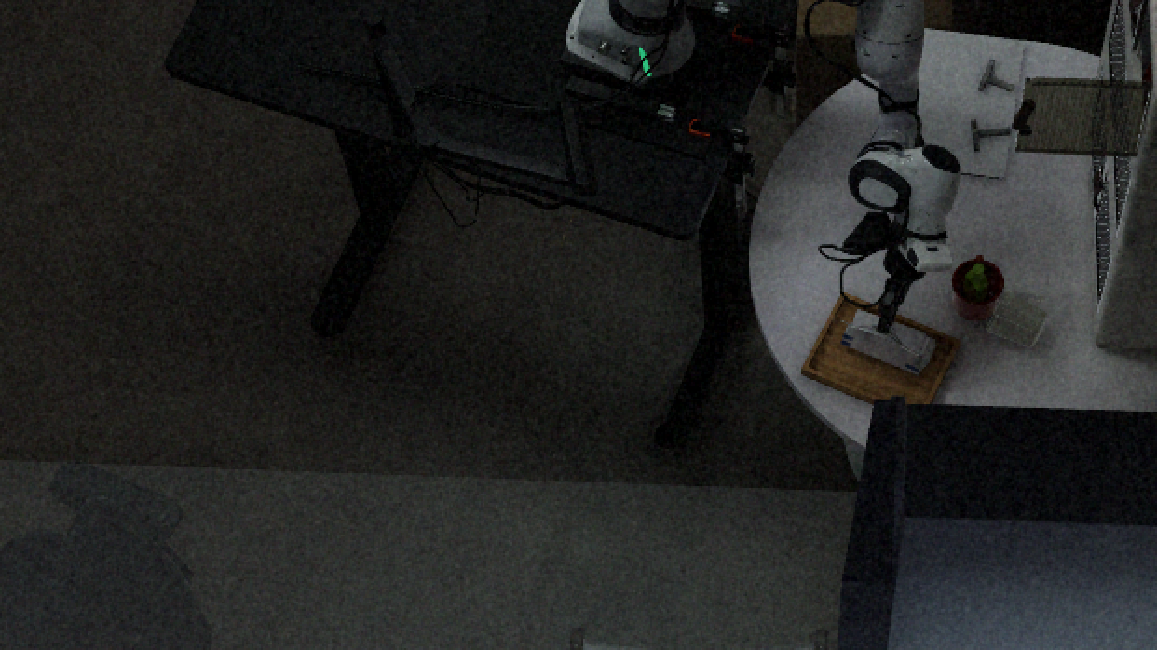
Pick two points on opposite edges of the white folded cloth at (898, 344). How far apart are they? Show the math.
Actual span ≈ 16.4 cm
Edge pixels: (846, 323), (930, 357)
Apparent span = √((930 − 846)² + (357 − 323)²) = 91 px
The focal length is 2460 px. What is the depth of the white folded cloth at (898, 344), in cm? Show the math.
Distance = focal length × actual span ÷ apparent span = 2460 × 16.4 ÷ 91 = 443.3 cm
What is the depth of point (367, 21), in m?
3.97
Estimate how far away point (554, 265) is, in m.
5.32
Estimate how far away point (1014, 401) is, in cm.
430.0
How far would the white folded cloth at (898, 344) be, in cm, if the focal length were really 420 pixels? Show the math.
Distance = focal length × actual span ÷ apparent span = 420 × 16.4 ÷ 91 = 75.7 cm
